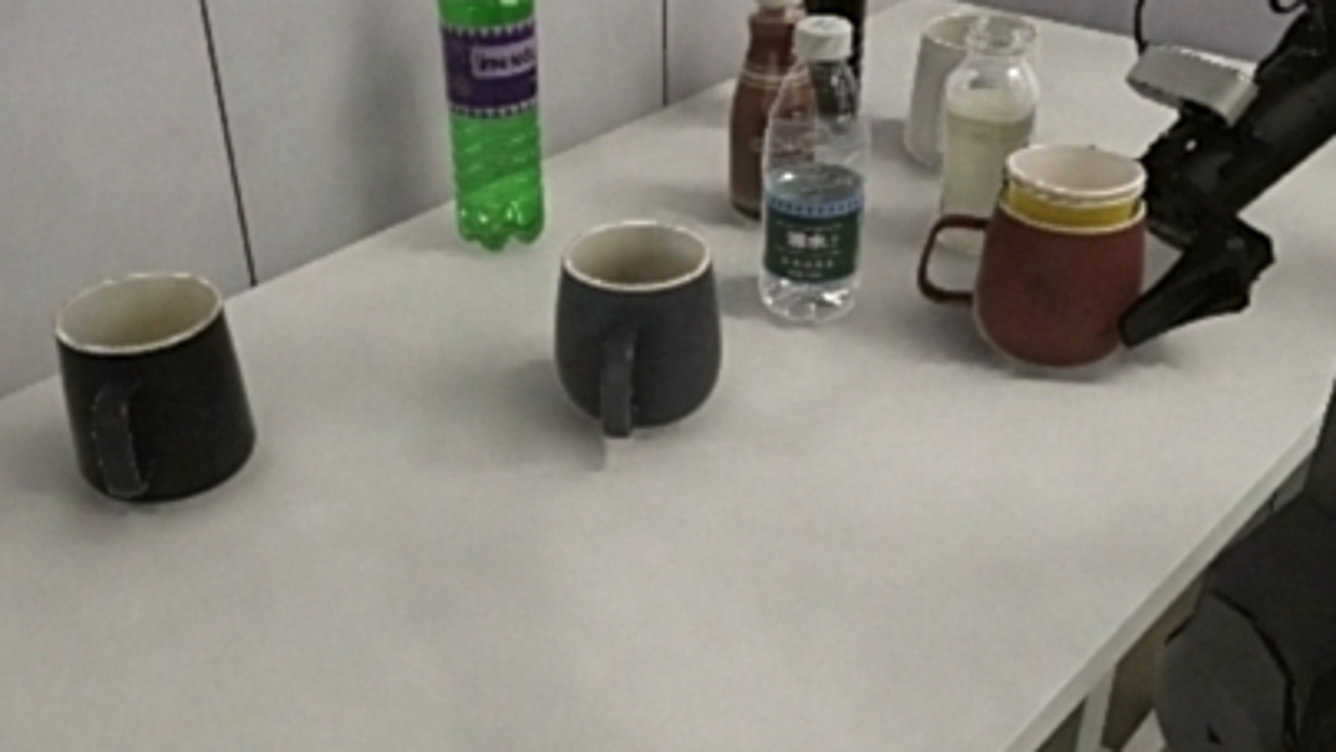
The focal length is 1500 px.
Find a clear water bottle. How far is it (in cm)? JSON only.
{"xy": [816, 206], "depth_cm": 85.7}
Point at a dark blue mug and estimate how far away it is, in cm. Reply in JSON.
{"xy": [648, 361], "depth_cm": 77.5}
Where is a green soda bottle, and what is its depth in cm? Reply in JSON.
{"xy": [496, 100], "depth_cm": 93.3}
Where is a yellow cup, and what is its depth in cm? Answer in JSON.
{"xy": [1047, 196], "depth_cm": 80.2}
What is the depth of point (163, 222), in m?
0.904
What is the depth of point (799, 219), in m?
0.864
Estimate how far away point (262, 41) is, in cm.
91.0
